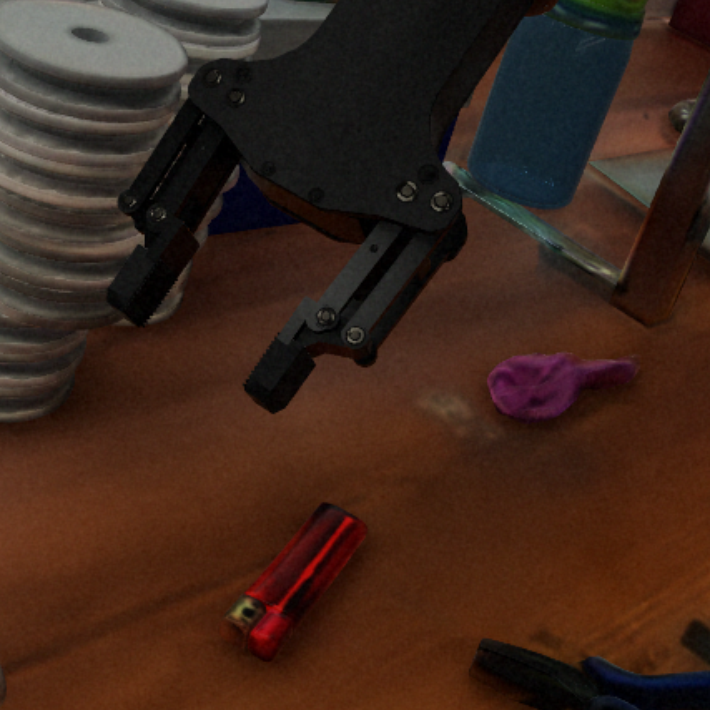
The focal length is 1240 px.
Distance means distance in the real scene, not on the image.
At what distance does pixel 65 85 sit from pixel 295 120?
0.10m

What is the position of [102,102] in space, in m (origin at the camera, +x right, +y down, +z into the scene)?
(-0.083, -0.083, 0.402)

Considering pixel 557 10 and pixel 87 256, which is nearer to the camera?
pixel 87 256

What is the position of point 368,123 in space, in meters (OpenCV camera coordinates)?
(0.004, -0.065, 0.346)

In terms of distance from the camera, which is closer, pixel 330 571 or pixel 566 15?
pixel 330 571

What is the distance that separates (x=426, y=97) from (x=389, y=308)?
60 millimetres

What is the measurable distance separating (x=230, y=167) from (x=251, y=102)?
24mm

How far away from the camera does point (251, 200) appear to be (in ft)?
2.14

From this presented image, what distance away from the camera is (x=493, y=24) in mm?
356

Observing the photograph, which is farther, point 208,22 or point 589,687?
point 208,22

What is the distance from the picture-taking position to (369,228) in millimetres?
353

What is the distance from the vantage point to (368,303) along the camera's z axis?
33.5 centimetres

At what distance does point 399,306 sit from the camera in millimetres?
350

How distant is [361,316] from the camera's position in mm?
335

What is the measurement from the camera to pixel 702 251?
79.8 centimetres

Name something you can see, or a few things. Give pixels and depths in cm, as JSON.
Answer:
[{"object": "blue water bottle", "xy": [566, 100], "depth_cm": 75.6}, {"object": "red lighter", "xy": [255, 626], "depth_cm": 41.1}]

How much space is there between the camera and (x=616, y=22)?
2.426ft

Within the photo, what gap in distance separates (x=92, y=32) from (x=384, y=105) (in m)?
0.13
